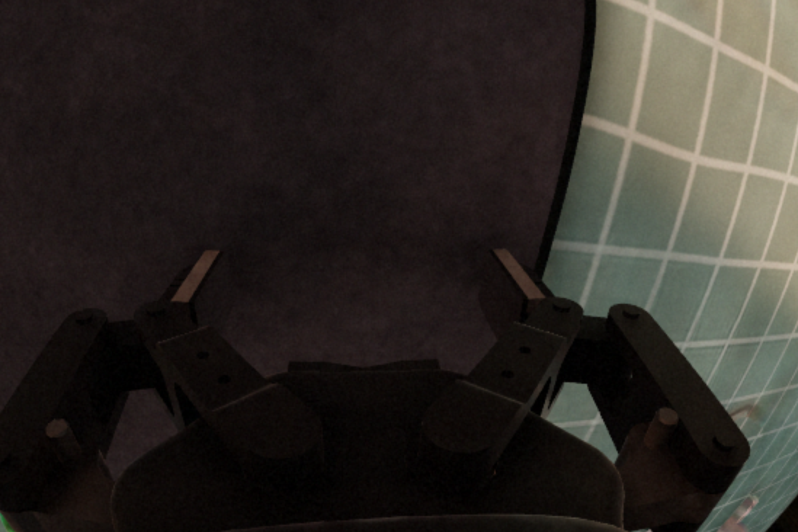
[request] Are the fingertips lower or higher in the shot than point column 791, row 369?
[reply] higher
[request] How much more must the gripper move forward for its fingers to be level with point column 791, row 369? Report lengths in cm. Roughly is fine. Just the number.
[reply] 1
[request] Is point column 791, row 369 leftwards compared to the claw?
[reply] nope
